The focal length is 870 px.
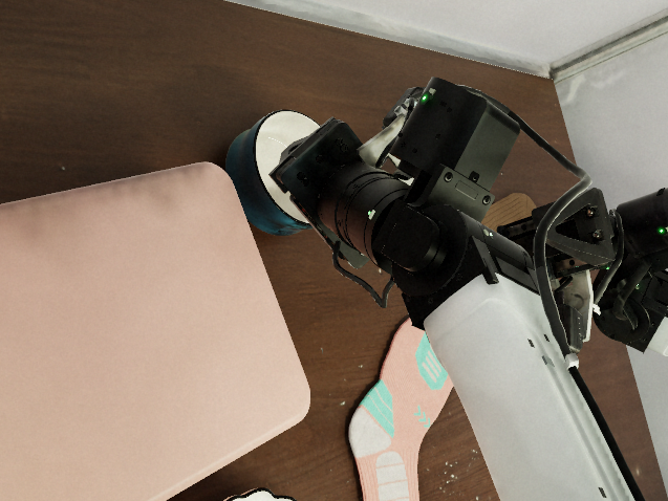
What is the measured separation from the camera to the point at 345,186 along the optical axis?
601mm

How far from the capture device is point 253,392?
0.652 meters

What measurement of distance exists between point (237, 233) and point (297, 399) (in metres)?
0.138

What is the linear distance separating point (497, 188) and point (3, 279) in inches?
29.13

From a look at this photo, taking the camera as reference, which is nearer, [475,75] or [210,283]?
[210,283]

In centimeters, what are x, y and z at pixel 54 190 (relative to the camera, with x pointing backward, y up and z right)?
(-67.7, 4.7, -21.7)

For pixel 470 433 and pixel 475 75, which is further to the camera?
pixel 475 75

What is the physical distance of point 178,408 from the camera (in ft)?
1.976

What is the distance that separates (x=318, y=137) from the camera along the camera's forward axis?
63.6 cm

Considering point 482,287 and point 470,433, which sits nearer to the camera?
point 482,287

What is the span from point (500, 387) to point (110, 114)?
17.28 inches

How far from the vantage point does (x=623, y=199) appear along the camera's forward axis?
1.346 meters

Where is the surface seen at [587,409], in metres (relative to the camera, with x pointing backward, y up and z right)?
(-0.437, -0.080, 0.128)

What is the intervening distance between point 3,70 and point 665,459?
1092 millimetres

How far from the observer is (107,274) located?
591 mm

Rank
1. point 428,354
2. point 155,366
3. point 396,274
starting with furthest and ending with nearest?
point 428,354 → point 155,366 → point 396,274

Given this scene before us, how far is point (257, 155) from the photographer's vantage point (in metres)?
0.828

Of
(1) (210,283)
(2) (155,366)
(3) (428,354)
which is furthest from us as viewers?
(3) (428,354)

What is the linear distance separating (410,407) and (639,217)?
11.64 inches

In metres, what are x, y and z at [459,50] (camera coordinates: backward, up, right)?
(-1.203, 0.279, 0.176)

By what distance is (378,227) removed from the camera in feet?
1.804

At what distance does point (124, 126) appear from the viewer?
0.740 meters

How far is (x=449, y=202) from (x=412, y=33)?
64.5 centimetres
